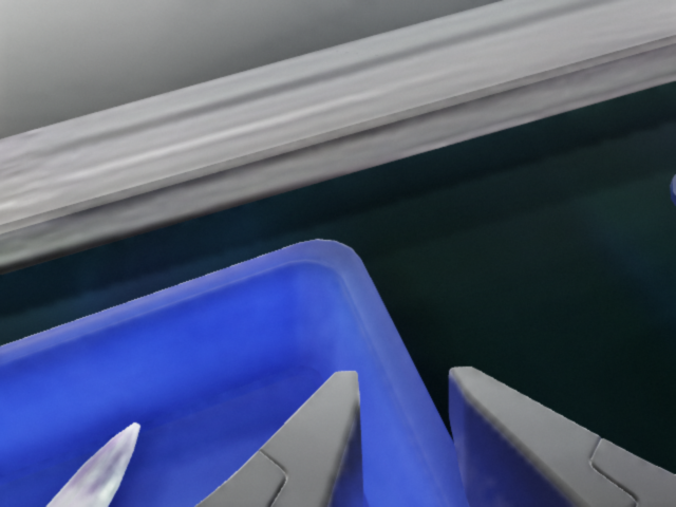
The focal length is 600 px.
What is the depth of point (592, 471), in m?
0.065
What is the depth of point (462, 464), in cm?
9.7
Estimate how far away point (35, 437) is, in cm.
16.1
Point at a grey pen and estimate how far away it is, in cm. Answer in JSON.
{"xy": [85, 493], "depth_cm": 14.2}
